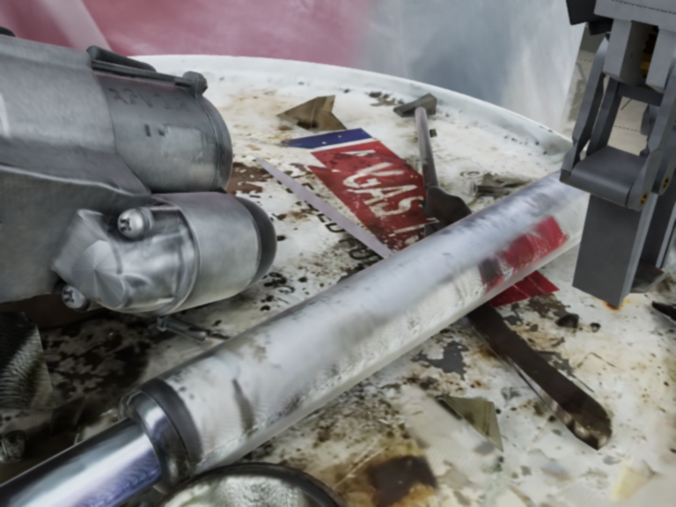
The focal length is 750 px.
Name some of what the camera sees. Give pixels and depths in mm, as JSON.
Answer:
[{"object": "dark flat bar", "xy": [552, 387], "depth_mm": 310}, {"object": "silver shock absorber", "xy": [229, 419], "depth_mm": 254}, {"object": "olive offcut", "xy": [466, 408], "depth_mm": 302}]

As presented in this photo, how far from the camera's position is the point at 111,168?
290mm

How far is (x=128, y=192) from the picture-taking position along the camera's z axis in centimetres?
28.7

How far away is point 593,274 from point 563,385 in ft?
0.180

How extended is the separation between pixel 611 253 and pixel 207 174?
0.628 ft

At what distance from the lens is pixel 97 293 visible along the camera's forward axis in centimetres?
28.2

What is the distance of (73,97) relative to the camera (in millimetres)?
287

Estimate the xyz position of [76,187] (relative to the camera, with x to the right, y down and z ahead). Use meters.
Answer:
(-0.094, -0.023, 0.269)

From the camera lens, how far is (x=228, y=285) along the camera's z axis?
0.330 m

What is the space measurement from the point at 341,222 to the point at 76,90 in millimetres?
181

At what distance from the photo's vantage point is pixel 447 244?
1.099 feet

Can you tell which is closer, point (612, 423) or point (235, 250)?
point (612, 423)

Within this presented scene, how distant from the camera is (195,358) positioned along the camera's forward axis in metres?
0.268

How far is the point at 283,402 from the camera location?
268mm

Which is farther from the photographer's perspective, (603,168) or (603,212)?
(603,212)

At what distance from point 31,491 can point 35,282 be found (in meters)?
0.090

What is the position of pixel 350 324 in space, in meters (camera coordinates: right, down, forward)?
(0.005, 0.027, 0.290)

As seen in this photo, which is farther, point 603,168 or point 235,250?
point 235,250
